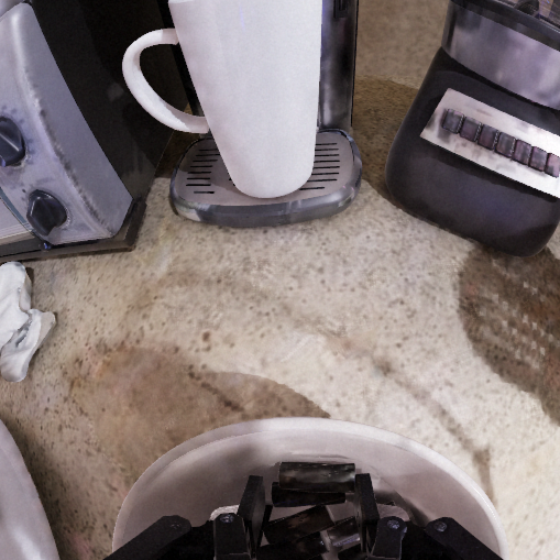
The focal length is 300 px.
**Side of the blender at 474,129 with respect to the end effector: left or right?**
right

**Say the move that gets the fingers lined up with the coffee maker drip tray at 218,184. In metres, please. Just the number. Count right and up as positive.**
-0.076, 0.191

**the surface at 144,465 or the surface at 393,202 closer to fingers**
surface at 144,465

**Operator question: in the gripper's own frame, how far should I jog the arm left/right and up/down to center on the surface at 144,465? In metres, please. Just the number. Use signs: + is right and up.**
-0.109, -0.012

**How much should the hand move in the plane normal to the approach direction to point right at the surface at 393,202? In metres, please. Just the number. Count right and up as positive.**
0.067, 0.178

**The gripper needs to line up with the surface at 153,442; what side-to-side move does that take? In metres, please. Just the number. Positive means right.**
-0.102

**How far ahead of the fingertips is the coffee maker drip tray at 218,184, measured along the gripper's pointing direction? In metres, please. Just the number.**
0.086

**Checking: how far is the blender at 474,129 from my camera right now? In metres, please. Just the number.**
0.164

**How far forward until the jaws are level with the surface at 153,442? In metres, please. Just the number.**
0.026

